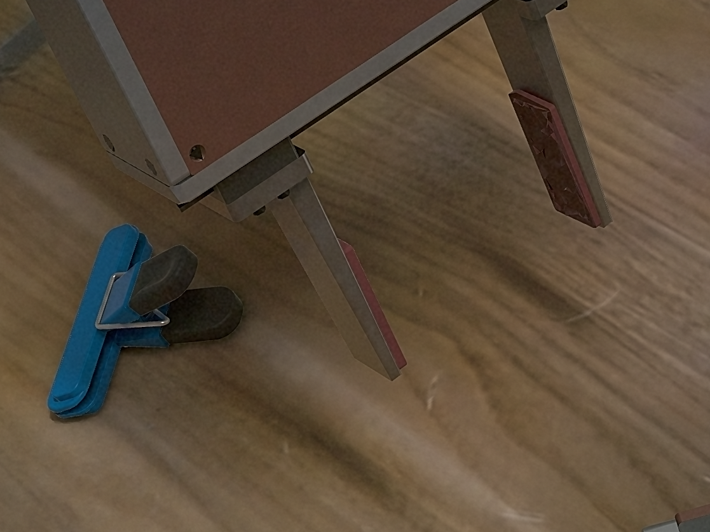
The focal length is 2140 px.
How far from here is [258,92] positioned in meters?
0.544

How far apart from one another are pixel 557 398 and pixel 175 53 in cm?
20.3

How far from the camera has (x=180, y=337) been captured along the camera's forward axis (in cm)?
74.9

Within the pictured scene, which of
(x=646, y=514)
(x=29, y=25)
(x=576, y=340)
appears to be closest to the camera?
(x=646, y=514)

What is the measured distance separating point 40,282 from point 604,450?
0.251 m

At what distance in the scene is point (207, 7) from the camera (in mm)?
530

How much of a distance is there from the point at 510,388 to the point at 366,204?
0.360ft

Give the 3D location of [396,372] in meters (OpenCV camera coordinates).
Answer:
(0.012, 0.030, 0.603)

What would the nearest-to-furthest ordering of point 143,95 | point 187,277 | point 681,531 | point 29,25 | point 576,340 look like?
point 681,531
point 143,95
point 576,340
point 187,277
point 29,25

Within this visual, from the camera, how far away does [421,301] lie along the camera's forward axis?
721 millimetres

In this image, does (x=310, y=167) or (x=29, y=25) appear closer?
(x=310, y=167)

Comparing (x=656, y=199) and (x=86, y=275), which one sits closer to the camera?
(x=656, y=199)

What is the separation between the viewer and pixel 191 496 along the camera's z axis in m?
0.706

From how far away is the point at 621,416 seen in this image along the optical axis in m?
0.658

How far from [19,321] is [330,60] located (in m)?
0.279

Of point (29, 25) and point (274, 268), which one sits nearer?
point (274, 268)

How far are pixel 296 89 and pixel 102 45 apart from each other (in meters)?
0.056

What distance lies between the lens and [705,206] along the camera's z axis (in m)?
0.699

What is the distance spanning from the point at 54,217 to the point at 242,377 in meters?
0.133

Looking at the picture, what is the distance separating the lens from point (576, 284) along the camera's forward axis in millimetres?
700

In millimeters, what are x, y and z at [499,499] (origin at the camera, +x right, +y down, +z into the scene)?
(44, 72, 656)

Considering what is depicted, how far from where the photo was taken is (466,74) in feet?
2.573

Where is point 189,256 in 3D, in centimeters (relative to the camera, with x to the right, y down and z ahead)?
(-5.7, -0.3, 73.1)
